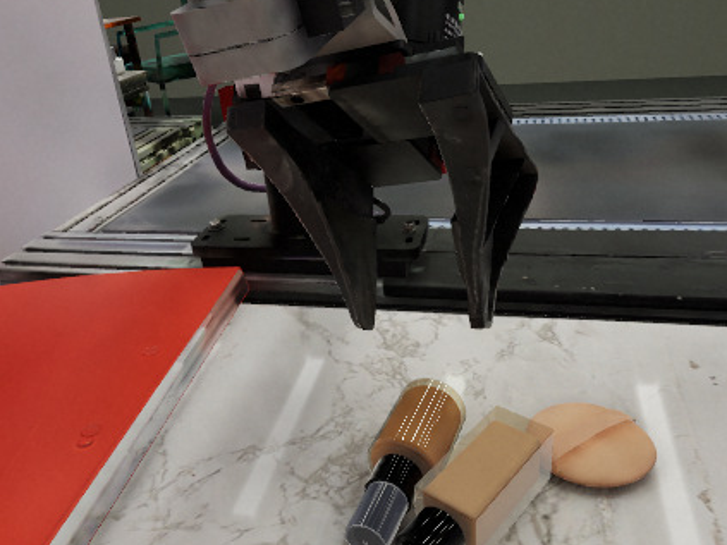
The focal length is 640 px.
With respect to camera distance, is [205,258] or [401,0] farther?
[205,258]

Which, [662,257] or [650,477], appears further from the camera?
[662,257]

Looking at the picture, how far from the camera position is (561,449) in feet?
1.044

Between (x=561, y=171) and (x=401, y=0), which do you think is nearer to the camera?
(x=401, y=0)

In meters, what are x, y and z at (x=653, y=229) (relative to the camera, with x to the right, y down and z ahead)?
(0.251, -0.037, 0.560)

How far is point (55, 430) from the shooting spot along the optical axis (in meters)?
0.351

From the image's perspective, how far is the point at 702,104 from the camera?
2.986 feet

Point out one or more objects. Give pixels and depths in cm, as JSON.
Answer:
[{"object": "peach round powder puff", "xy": [598, 451], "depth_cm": 31.7}, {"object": "red folder", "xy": [66, 408], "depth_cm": 36.9}, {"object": "brown foundation bottle", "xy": [399, 463], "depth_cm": 29.2}]

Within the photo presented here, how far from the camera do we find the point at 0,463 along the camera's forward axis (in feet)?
1.087

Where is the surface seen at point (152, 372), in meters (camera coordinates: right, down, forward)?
(-0.131, 0.062, 0.394)

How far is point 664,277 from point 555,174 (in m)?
0.241

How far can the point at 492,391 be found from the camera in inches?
15.03

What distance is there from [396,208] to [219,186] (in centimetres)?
23.5

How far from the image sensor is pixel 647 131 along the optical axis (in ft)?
2.649

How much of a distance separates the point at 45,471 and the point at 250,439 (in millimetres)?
105

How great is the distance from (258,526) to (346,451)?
0.064 metres

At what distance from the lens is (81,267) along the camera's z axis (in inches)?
23.78

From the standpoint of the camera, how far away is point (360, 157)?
30.8 centimetres
